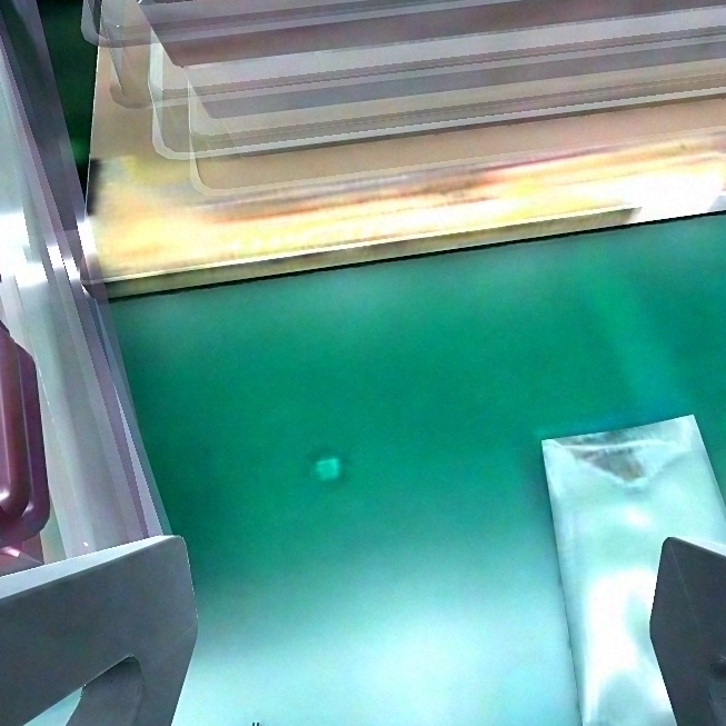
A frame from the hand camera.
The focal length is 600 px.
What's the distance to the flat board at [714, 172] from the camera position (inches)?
Roughly 10.0 in from the viewpoint.
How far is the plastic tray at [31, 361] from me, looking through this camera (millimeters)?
Maybe 139 mm.
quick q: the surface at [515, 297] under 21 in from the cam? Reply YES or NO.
YES
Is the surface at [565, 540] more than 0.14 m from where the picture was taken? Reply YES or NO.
YES
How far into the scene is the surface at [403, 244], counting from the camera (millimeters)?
It's roughly 251 mm from the lens.
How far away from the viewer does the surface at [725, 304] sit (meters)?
Somewhere near 0.234 m.
